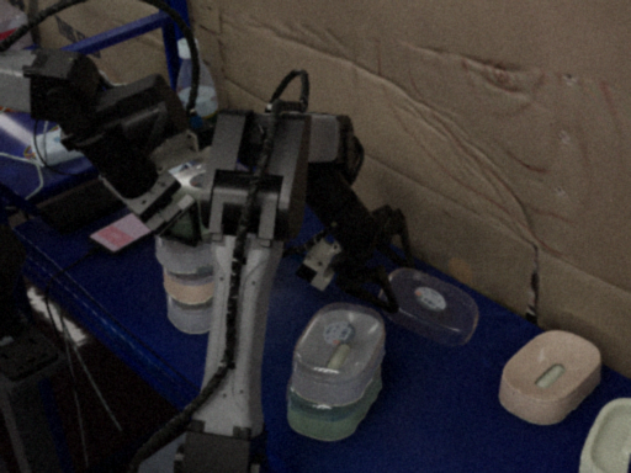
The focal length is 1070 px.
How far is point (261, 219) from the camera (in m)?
1.036
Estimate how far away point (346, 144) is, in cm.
127.5
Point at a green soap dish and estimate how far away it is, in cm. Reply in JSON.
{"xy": [318, 426], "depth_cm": 125.5}
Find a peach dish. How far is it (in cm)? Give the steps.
Pixel: (582, 359)
Endpoints: (522, 348), (577, 403)
Apparent size = √((577 − 522)² + (403 − 348)²) = 78 px
Actual size ≈ 9.6 cm
Depth = focal length × actual size ÷ apparent size = 1070 × 9.6 ÷ 78 = 131.7 cm
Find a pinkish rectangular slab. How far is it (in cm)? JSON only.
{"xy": [116, 232], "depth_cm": 162.9}
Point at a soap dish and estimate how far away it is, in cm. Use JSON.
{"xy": [309, 391], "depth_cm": 123.8}
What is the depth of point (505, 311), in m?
1.440
